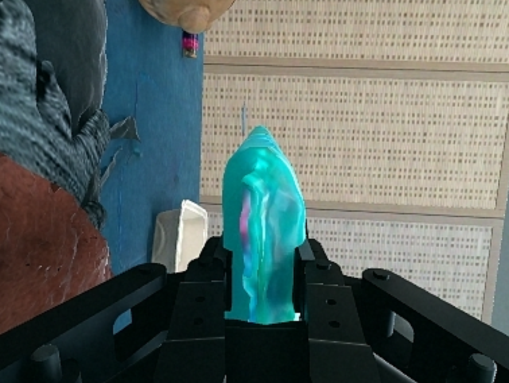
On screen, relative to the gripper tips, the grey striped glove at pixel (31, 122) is higher.
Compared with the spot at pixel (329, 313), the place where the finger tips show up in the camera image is higher.
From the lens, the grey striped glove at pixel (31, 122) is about 17.3 cm away.
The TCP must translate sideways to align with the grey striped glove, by 12.1 cm to the left.
